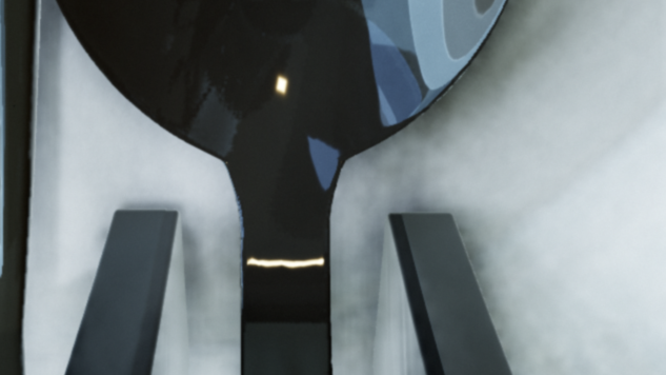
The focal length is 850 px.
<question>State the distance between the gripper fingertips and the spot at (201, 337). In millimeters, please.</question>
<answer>16 mm</answer>
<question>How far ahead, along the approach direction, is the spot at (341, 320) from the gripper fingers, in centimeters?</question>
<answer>0.5 cm</answer>
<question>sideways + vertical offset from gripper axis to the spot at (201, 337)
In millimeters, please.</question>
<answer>left by 10 mm / down by 11 mm</answer>
